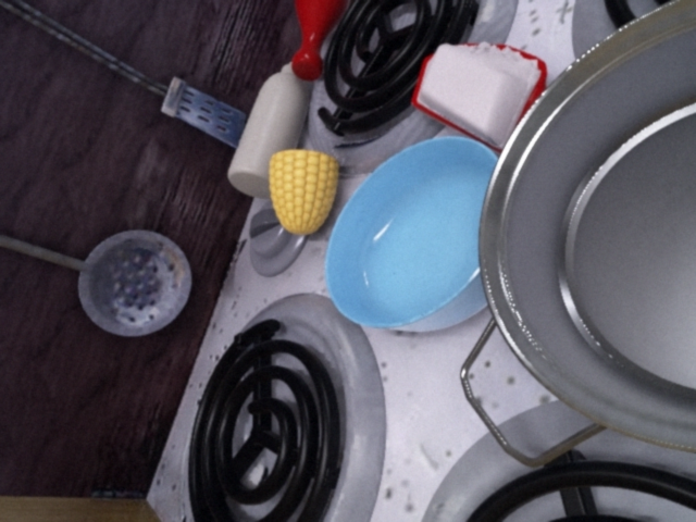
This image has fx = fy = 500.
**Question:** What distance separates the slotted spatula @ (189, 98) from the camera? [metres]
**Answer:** 0.279 meters

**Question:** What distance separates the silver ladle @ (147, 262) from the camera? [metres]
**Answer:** 0.275 meters

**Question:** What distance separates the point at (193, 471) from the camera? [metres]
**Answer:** 0.244 meters

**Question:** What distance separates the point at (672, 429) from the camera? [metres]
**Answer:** 0.099 meters

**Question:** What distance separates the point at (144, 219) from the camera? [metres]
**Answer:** 0.279 meters

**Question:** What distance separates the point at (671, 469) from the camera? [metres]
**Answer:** 0.118 meters

